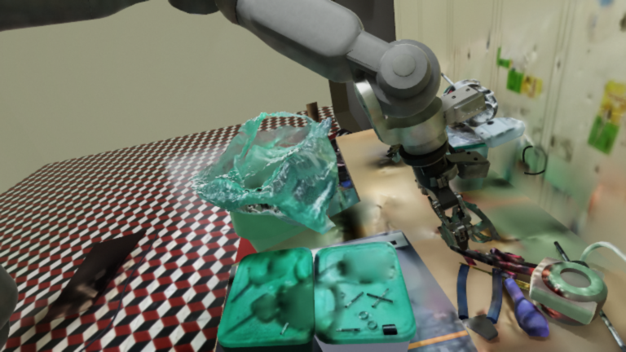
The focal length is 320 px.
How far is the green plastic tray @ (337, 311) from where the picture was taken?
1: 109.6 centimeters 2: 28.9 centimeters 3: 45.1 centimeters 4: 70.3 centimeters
3
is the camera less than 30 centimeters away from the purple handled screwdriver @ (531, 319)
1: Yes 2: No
2
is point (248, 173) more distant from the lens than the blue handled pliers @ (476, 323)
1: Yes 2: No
1
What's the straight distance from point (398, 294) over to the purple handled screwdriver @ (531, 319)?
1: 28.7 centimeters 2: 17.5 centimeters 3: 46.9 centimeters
2
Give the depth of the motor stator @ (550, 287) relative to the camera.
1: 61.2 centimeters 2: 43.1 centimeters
2
